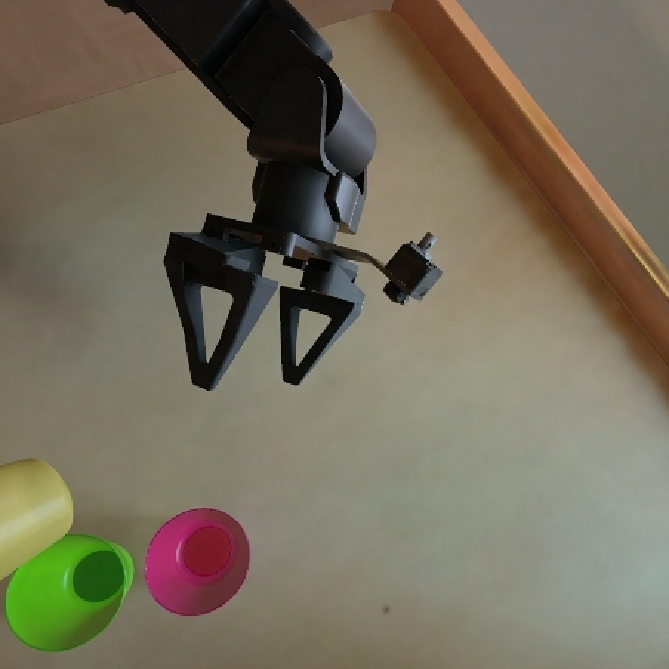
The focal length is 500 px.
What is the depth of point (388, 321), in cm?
58.2
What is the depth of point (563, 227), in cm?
69.1
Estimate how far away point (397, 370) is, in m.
0.566
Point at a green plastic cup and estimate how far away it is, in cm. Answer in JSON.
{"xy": [95, 585], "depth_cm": 43.8}
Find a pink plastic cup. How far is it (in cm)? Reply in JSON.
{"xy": [181, 566], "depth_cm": 45.7}
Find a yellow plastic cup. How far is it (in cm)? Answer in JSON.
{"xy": [21, 523], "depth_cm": 29.0}
